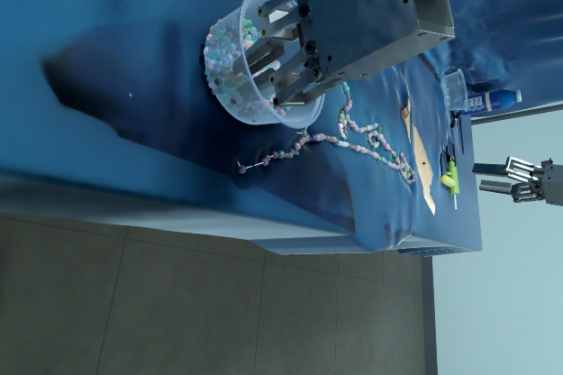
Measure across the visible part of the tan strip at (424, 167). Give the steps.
Physical size ≈ 23.5 cm
Edge pixels: (413, 123), (435, 211)
Apparent size = √((435 - 413)² + (211 - 123)²) = 91 px
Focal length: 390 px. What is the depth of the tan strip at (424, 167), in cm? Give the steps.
Distance = focal length × physical size / apparent size = 390 × 23.5 / 91 = 100.7 cm
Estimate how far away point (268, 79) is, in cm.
32.7
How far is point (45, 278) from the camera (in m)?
0.89
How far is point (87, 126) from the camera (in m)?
0.27
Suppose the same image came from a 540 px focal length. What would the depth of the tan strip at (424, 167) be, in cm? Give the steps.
Distance = focal length × physical size / apparent size = 540 × 23.5 / 91 = 139.5 cm
